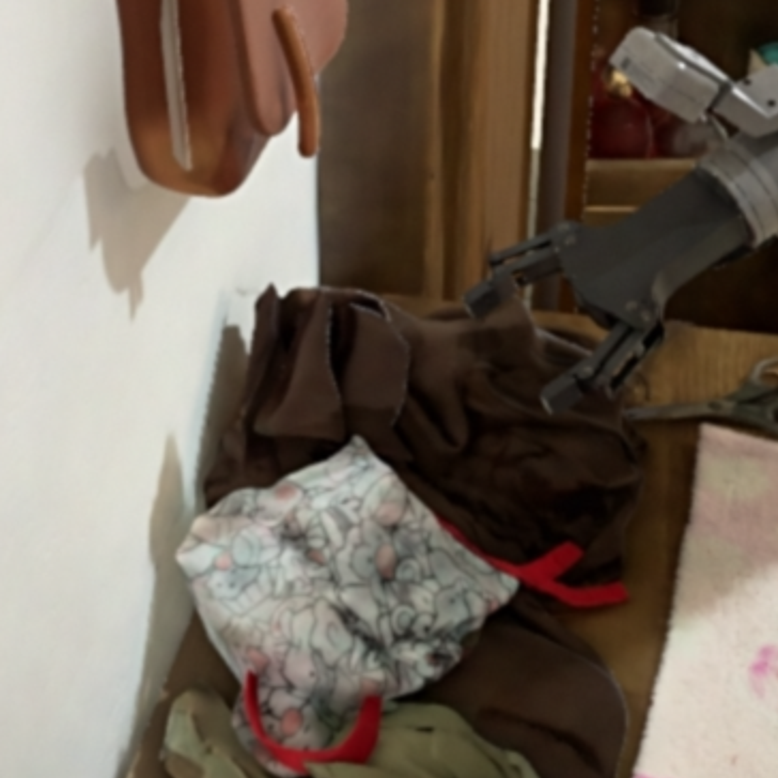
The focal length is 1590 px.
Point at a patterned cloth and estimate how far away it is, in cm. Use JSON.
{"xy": [349, 590], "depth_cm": 84.0}
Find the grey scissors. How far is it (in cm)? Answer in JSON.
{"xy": [761, 411], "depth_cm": 108.2}
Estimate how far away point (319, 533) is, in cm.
86.1
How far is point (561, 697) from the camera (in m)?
0.825
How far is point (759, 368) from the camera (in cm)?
112.7
